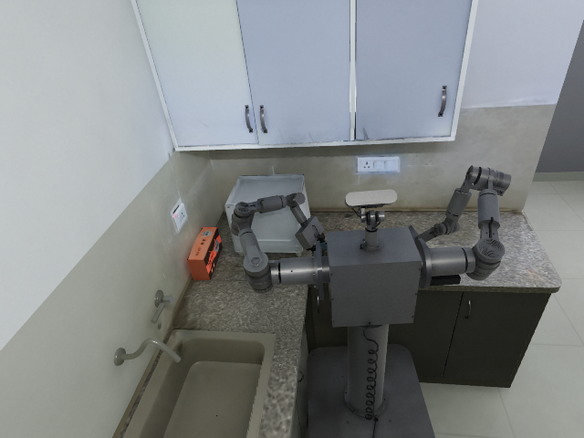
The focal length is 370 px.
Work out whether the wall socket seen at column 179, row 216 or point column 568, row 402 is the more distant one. point column 568, row 402
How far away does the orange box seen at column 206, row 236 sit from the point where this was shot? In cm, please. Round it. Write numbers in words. one hundred ninety centimetres
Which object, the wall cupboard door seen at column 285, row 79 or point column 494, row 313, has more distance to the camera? point column 494, row 313
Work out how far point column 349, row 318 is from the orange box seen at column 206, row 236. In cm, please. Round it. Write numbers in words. ninety-three centimetres
